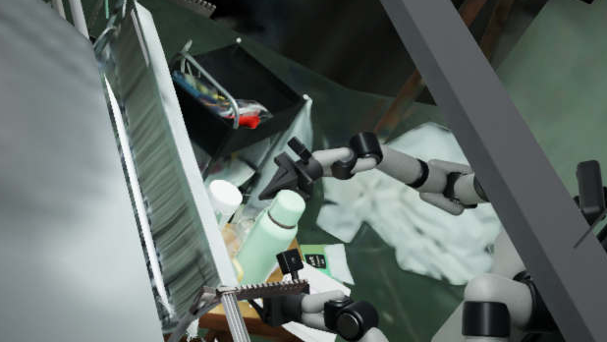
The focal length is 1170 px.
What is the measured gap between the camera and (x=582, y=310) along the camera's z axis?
1213mm

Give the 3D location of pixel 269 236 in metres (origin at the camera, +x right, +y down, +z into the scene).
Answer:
(-0.066, 0.127, 2.282)

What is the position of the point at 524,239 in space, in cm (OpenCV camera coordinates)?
(24.4, 7.5, 129.6)

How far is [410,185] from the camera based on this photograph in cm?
259.2

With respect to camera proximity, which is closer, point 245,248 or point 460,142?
point 460,142

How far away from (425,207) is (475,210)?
0.202 metres

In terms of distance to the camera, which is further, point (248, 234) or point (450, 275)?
point (450, 275)

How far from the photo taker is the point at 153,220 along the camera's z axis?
6.307ft

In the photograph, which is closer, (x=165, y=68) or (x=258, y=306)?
(x=165, y=68)

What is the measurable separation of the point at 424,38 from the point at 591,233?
35.0cm

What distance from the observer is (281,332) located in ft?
8.018

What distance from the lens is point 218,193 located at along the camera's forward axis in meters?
2.307

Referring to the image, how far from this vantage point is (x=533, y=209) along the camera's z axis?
1.325m

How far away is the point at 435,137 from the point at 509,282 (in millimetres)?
1872

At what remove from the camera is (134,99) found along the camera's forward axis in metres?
2.114

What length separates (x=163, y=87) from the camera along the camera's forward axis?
2.021 metres

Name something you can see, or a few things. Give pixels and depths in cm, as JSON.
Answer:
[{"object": "brown slotted comb plate", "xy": [298, 287], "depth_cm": 180.6}]

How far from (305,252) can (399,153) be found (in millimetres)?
425
